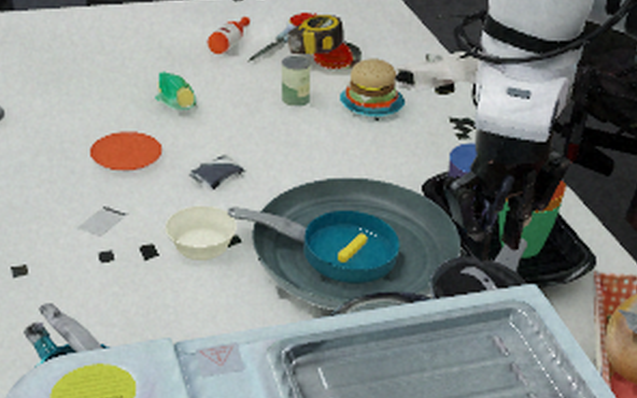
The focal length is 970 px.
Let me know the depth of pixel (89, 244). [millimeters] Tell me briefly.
1196 mm.

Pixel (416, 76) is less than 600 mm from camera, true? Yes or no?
No.

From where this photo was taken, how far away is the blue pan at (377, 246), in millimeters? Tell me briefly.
Approximately 1196 mm.

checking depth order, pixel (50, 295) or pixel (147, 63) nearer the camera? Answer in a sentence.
Pixel (50, 295) sits closer.

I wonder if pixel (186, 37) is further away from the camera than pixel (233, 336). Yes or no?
Yes.

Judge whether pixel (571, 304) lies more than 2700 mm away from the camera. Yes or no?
No.

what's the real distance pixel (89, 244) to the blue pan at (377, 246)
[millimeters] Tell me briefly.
roughly 347 mm

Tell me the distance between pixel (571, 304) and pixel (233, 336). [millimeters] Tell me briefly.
Straight line: 513 mm.

